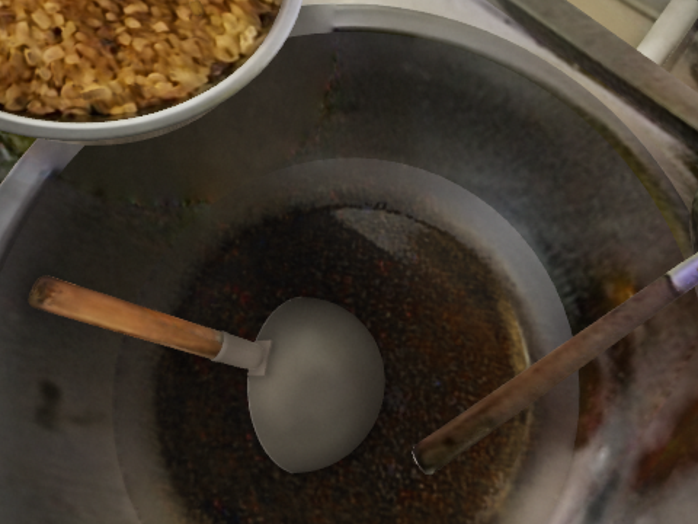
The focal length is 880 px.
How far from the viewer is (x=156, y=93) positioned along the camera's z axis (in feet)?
2.59

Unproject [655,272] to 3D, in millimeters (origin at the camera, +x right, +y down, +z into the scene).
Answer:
(358, 15, 996)

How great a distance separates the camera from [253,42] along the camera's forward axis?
0.82 meters

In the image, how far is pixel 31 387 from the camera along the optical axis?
887 mm

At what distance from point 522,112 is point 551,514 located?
1.518 ft

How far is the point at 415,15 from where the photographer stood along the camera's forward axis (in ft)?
3.21

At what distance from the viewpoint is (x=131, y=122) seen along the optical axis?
0.77m

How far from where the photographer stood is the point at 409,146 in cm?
106.7

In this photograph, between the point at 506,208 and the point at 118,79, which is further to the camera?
the point at 506,208

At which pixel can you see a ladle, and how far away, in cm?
(326, 390), 98.2 cm

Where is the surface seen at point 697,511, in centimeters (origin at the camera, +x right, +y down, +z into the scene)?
(36.5, 26.2, 91.2)

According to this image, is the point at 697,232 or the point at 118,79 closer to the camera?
the point at 118,79

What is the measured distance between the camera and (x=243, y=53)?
0.81 metres

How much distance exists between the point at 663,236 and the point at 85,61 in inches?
25.15

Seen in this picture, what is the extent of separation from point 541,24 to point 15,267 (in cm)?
63.3

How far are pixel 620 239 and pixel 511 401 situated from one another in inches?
13.22

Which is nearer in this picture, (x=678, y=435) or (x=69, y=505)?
(x=69, y=505)

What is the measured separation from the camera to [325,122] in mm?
1036
